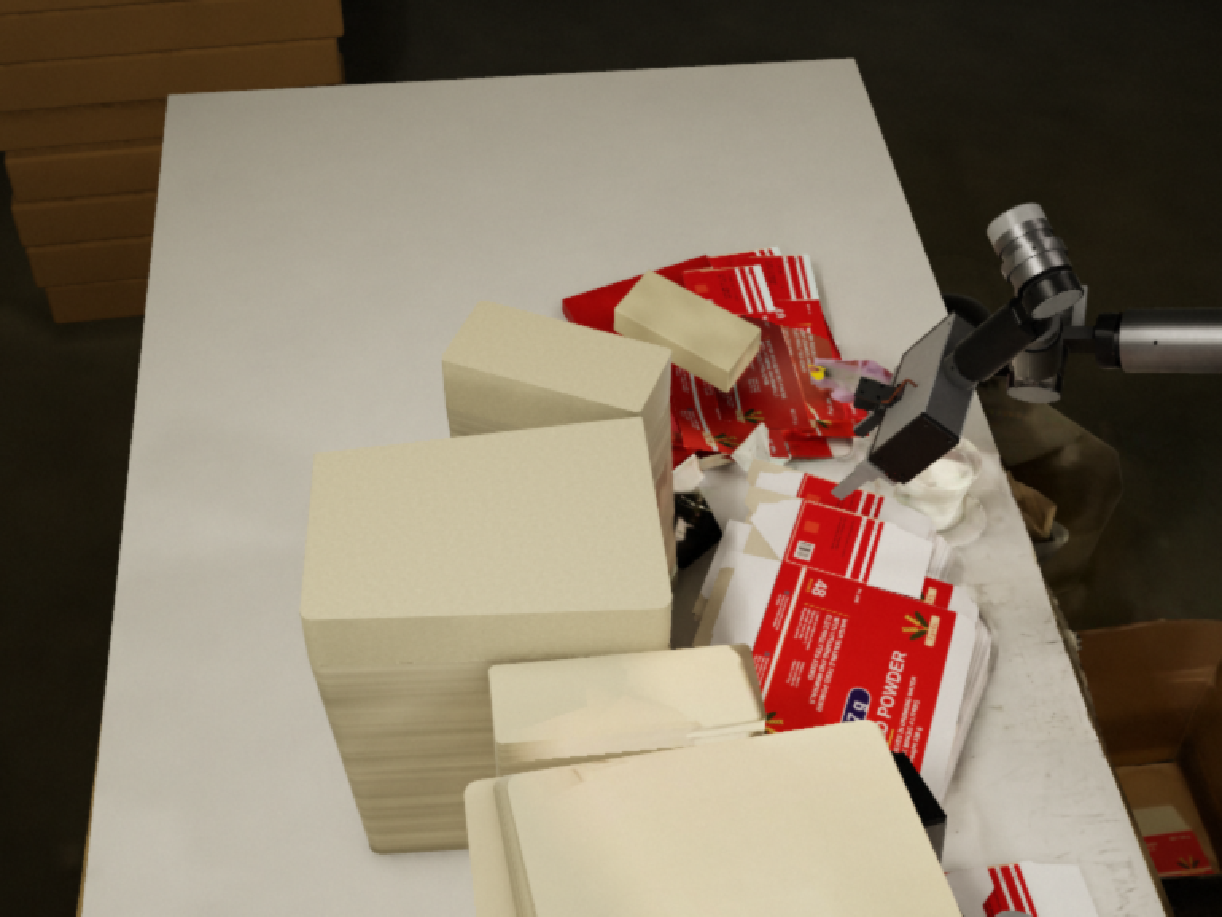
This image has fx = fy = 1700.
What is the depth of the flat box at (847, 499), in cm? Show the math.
True size ≈ 20.3 cm
Edges: (749, 469), (930, 525)
Size in pixels = sqrt((930 - 749)^2 + (525 - 469)^2) = 189 px
Depth = focal length * true size / size in pixels = 1700 * 20.3 / 189 = 182.6 cm
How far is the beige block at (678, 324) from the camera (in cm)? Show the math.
True size ≈ 17.3 cm
Edges: (625, 295), (749, 363)
Size in pixels = sqrt((749 - 625)^2 + (363 - 295)^2) = 141 px
Depth = focal length * true size / size in pixels = 1700 * 17.3 / 141 = 208.6 cm
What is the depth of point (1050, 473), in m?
2.69
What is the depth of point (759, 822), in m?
1.28
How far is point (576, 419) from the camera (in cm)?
157.7
